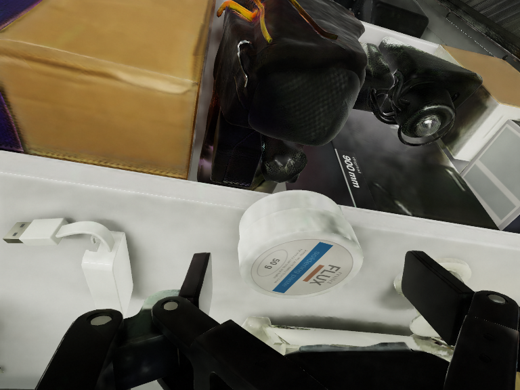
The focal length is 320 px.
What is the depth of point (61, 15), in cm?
26.9
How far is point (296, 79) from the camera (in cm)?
32.2
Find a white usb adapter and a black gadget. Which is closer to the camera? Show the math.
White usb adapter: pixel (104, 267), depth ≈ 17.1 cm
Black gadget: pixel (416, 104), depth ≈ 42.6 cm
Comparison: 17.1 < 42.6
Answer: white usb adapter
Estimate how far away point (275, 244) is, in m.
0.151
